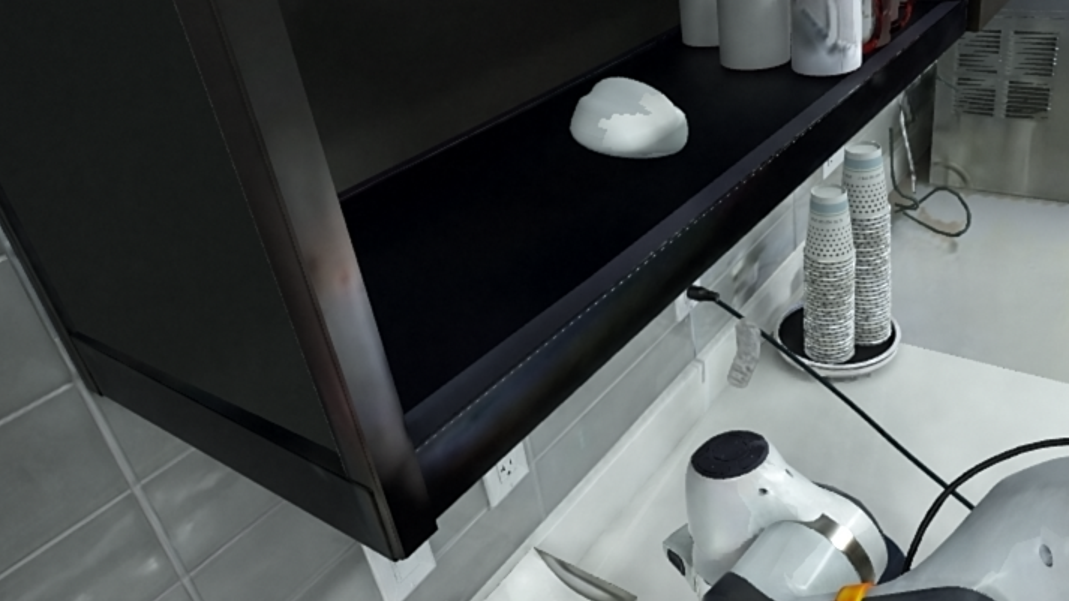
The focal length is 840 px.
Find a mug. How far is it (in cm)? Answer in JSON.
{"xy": [837, 3], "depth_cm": 86.7}
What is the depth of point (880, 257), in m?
1.450
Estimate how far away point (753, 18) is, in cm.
92.4
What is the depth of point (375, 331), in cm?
38.4
